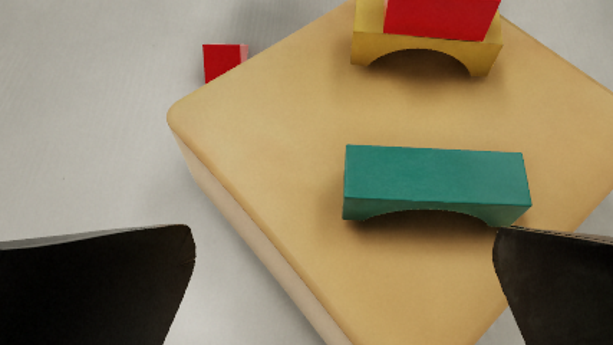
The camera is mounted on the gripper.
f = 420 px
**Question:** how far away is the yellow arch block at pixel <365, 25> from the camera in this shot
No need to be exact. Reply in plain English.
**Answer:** That's 0.21 meters.

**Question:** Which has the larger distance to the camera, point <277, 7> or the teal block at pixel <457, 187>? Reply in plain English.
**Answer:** Point <277, 7>, by depth.

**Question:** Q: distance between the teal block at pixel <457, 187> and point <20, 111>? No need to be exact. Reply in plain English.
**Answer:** Just about 0.29 meters.

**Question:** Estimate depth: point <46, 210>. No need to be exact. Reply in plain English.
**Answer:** 0.27 meters or so.

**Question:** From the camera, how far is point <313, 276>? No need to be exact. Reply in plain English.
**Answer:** Estimated at 0.18 meters.

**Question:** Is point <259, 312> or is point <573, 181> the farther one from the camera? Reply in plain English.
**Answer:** Point <259, 312> is further.

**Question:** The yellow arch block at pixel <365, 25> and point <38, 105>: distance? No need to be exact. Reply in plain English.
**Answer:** 0.23 meters

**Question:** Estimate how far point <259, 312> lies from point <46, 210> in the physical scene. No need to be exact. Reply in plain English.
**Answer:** That's roughly 0.14 meters.

